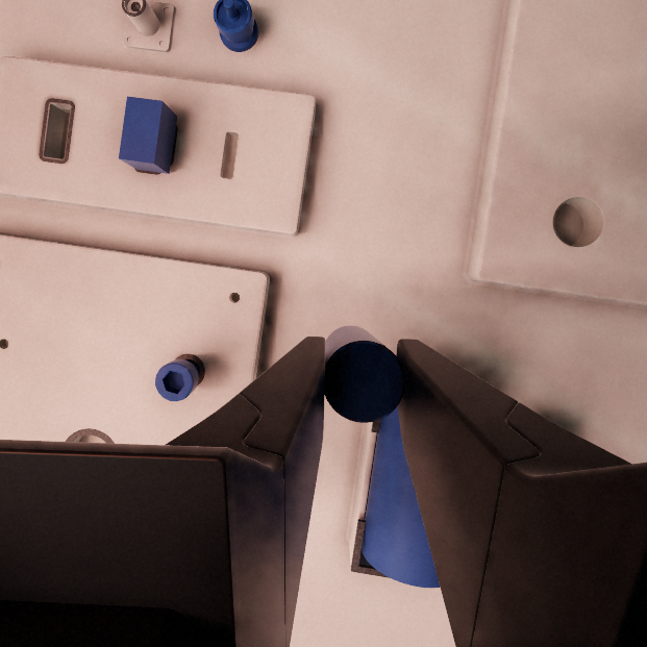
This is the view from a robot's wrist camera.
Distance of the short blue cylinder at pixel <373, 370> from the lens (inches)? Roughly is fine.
Seen from the camera, the short blue cylinder at pixel <373, 370> lies at a depth of 4 in.

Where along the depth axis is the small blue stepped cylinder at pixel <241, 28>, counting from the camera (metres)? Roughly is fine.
Measured from the camera, the small blue stepped cylinder at pixel <241, 28> is 0.17 m away.

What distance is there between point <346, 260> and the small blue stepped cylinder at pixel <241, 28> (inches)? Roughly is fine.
The distance of point <346, 260> from the small blue stepped cylinder at pixel <241, 28> is about 4 in.

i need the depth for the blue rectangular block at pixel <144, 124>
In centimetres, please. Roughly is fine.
The z-distance from the camera to the blue rectangular block at pixel <144, 124> is 16 cm.

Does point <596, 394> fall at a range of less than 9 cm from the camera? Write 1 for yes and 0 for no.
0

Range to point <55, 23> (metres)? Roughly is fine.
Point <55, 23> lies at roughly 0.18 m from the camera.

